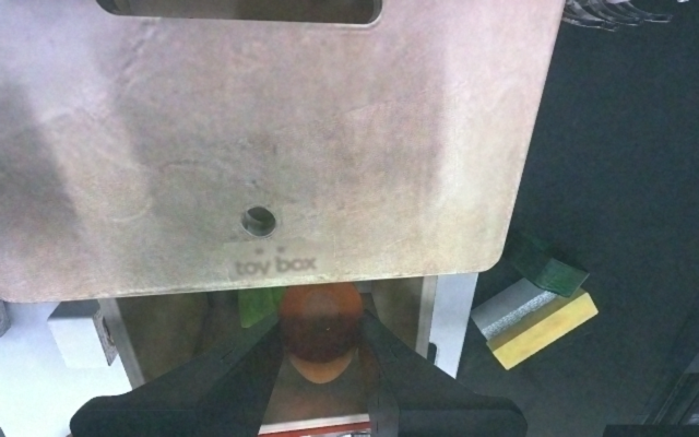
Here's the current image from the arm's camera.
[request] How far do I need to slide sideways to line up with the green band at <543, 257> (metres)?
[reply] Right 0.128 meters
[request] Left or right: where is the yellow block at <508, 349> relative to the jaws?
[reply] Right
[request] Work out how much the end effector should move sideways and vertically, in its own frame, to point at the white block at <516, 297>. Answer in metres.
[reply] Right 0.130 meters / down 0.055 meters
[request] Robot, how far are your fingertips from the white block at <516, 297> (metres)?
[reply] Roughly 0.168 meters
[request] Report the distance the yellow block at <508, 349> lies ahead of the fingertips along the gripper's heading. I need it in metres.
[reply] Roughly 0.071 meters
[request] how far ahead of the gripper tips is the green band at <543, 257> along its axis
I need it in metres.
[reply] Roughly 0.067 meters
